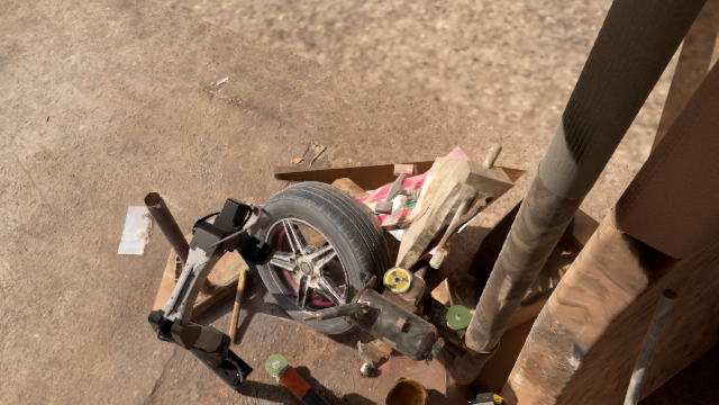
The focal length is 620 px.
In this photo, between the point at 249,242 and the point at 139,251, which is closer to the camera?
the point at 249,242

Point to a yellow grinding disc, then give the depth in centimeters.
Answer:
(401, 287), 176.0 centimeters

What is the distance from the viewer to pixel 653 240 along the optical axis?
3.260 ft

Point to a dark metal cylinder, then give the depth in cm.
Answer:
[380, 322], 163.5 cm

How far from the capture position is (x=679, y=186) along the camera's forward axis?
34.39 inches

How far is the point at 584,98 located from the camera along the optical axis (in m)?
0.849

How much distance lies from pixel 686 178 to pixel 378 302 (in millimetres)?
948

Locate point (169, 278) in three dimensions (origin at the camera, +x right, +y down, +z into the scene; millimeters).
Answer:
(-708, 282, 2295)

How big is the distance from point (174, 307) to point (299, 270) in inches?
27.69

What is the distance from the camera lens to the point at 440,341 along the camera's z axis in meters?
1.601

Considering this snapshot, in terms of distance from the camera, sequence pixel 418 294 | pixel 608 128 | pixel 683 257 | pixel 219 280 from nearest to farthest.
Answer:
pixel 608 128, pixel 683 257, pixel 418 294, pixel 219 280

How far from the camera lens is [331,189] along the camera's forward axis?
2.016 meters

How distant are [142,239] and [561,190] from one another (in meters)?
1.893

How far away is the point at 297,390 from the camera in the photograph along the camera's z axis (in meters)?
2.120

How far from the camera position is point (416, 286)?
176.7 cm

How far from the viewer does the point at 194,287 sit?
145.9 cm

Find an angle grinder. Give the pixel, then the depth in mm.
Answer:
[280,372], 2120 mm

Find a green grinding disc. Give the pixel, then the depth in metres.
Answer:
(458, 309), 1.844 metres

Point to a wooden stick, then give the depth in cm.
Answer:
(234, 327), 225.2 cm

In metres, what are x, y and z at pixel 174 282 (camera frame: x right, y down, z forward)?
(-0.684, 0.297, 2.286)

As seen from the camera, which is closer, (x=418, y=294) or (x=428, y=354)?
(x=428, y=354)

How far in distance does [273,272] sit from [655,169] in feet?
5.021
